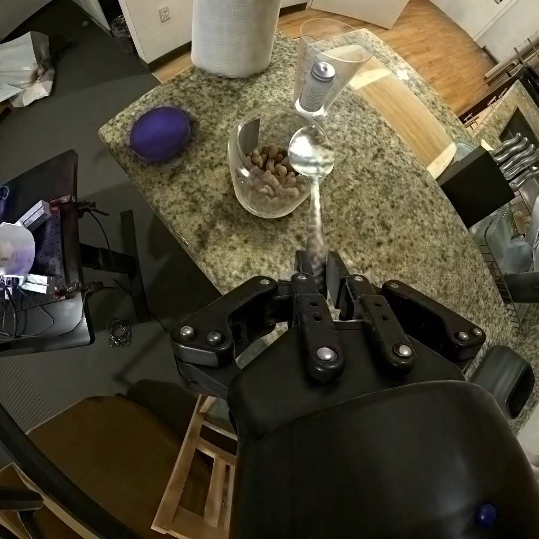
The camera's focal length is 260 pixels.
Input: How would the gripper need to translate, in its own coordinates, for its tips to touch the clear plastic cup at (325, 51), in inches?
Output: 2.4 in to the right, 10.1 in up and 12.5 in forward from the fingertips.
